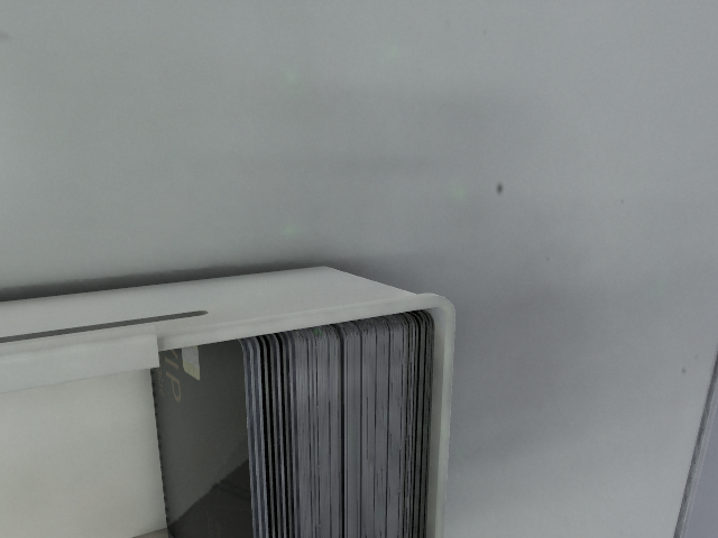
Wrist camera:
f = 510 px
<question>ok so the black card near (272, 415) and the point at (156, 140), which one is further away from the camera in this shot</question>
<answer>the point at (156, 140)</answer>
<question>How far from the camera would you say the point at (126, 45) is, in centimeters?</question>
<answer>around 13.6 centimeters</answer>
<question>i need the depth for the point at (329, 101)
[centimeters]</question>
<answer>around 16.5 centimeters</answer>
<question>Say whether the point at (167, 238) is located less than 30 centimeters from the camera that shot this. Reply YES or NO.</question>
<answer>YES</answer>
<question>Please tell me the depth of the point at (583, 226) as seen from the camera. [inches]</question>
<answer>around 9.0 inches</answer>
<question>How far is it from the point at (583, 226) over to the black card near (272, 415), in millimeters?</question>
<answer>around 171 millimeters</answer>
